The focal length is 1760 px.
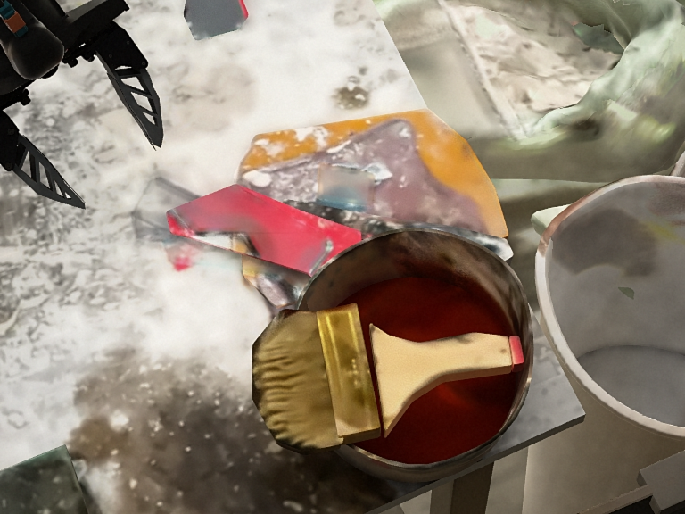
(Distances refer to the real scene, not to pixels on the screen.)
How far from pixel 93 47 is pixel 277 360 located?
0.834ft

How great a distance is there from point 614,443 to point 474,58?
0.48 metres

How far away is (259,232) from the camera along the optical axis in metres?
1.30

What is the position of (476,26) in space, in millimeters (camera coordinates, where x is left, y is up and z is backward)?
(-141, 241, -1845)

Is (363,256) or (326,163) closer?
(363,256)

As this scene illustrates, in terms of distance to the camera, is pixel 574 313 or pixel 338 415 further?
pixel 574 313

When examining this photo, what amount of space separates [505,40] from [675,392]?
408 mm

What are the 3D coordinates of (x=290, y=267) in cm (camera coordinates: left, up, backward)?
(3.8, -0.7, -128.7)

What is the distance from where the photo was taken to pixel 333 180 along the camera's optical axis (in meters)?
1.33

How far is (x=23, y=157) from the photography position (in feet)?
4.01

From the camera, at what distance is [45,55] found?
1.14 m

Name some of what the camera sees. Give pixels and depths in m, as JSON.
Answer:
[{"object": "red scraper", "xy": [241, 210], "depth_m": 1.312}, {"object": "paint brush", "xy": [308, 410], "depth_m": 1.156}]

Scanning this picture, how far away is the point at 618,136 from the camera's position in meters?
1.85

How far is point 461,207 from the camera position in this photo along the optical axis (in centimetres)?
131.8

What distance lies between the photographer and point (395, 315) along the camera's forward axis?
126.4cm

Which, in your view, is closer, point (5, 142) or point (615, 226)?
point (5, 142)

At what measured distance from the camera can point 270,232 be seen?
1303 millimetres

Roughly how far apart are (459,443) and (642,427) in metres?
0.30
